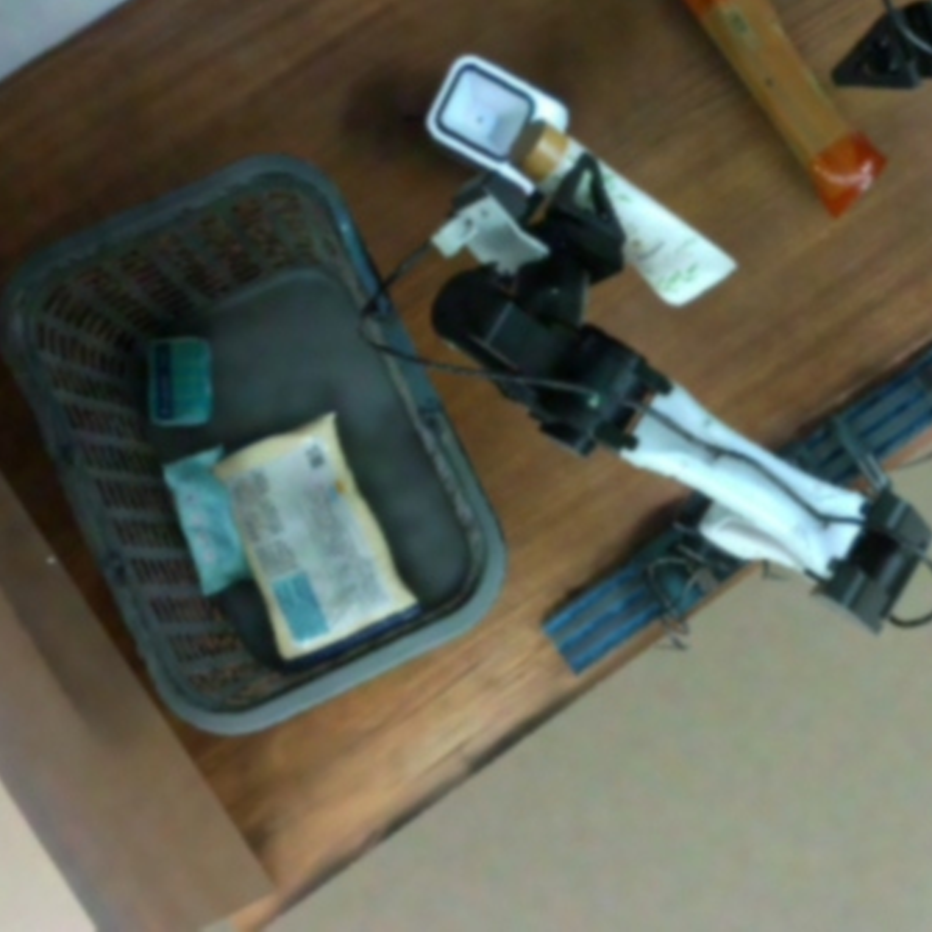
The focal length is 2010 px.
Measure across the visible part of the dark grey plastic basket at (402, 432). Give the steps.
Real size ≈ 43.4 cm
Opposite edges: (135, 206), (364, 681)
Size in the image = √((364 - 135)² + (681 - 206)²) = 527 px
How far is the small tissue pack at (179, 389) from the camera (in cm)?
187.3
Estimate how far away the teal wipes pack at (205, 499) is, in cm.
184.2
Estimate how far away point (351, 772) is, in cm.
187.7
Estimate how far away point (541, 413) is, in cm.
147.3
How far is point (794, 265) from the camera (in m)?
1.966
